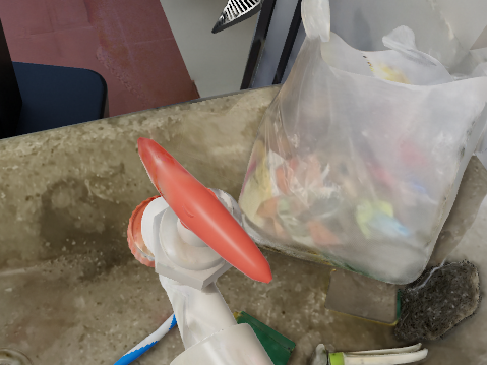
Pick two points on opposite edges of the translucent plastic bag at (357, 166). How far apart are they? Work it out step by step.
True size ≈ 33.6 cm
Opposite edges: (324, 264), (406, 26)
Apparent size = √((406 - 324)² + (264 - 26)²) = 252 px
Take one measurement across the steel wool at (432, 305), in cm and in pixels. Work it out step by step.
True size ≈ 14.0 cm
Opposite edges: (394, 335), (477, 271)
Apparent size = √((477 - 394)² + (335 - 271)²) = 105 px
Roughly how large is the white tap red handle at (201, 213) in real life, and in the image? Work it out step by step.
True size ≈ 6.1 cm
Opposite edges: (138, 138), (258, 281)
Apparent size = √((258 - 138)² + (281 - 138)²) = 187 px
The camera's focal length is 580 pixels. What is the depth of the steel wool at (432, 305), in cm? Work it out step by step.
Depth = focal length · true size / apparent size = 580 · 14.0 / 105 = 77.3 cm
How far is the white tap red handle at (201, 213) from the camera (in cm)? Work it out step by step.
Depth = focal length · true size / apparent size = 580 · 6.1 / 187 = 18.9 cm
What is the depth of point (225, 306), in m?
0.212
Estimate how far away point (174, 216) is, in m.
0.200
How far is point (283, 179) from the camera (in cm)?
72.9
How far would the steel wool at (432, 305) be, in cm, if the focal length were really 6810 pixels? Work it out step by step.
Depth = focal length · true size / apparent size = 6810 · 14.0 / 105 = 908.0 cm
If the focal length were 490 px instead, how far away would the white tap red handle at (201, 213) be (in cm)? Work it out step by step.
Depth = focal length · true size / apparent size = 490 · 6.1 / 187 = 16.0 cm
